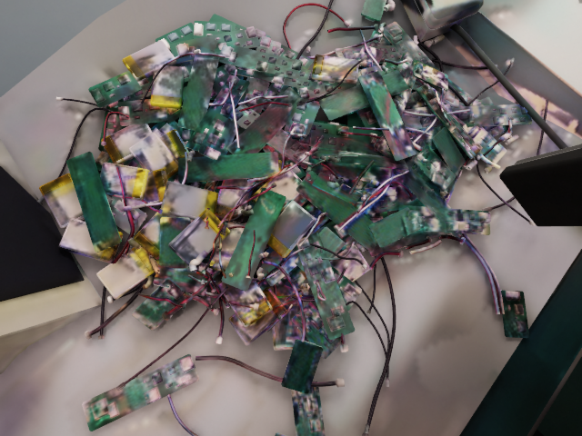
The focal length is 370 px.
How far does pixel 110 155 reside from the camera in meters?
0.256

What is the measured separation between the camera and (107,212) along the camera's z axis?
240 mm

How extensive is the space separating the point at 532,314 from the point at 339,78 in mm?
218

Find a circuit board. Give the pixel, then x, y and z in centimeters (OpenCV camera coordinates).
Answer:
(443, 118), at (11.4, -7.5, 28.1)

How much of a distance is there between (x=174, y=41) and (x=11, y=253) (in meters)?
0.184

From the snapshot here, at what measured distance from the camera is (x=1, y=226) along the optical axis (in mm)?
221

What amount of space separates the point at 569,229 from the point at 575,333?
0.078 meters

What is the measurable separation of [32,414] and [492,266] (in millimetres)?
313

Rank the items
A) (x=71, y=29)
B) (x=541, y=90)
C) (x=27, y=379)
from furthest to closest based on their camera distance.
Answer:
(x=541, y=90) > (x=71, y=29) > (x=27, y=379)

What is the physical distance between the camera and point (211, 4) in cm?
31.0

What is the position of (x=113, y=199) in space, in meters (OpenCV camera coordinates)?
(-0.119, -0.013, 0.251)

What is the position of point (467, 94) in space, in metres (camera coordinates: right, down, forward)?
(0.146, -0.101, 0.308)

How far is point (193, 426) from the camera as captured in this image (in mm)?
225

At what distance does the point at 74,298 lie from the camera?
0.740 ft

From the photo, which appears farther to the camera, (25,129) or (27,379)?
(25,129)

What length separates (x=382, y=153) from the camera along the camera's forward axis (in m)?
0.262

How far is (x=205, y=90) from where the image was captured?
26.9 centimetres

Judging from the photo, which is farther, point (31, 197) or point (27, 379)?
point (31, 197)
